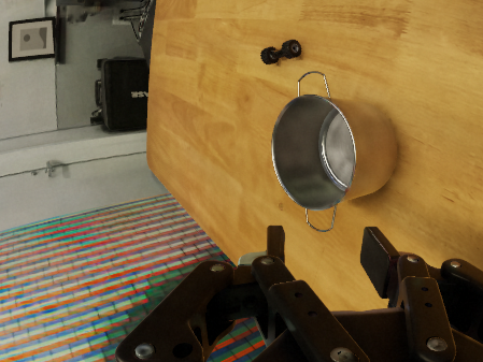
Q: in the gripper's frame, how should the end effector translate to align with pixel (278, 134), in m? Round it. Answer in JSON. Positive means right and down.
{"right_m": -0.02, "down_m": -0.04}
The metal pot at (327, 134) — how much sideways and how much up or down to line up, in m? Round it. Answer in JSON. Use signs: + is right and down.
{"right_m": 0.03, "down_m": -0.04}
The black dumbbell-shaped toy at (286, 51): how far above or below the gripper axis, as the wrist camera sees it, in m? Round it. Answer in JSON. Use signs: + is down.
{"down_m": -0.13}
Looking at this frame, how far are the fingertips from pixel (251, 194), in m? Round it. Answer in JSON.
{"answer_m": 0.29}
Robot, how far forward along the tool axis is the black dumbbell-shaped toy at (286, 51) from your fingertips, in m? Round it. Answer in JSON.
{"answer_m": 0.20}
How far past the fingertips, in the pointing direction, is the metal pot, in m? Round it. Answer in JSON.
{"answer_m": 0.17}
